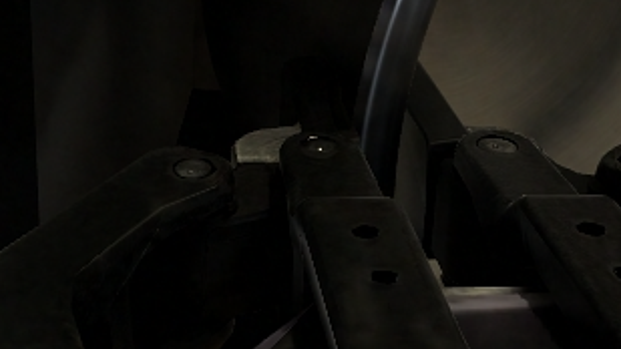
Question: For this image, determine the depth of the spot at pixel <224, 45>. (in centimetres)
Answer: 22

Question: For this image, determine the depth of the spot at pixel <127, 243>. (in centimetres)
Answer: 11

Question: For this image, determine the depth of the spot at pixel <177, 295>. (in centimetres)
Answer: 13

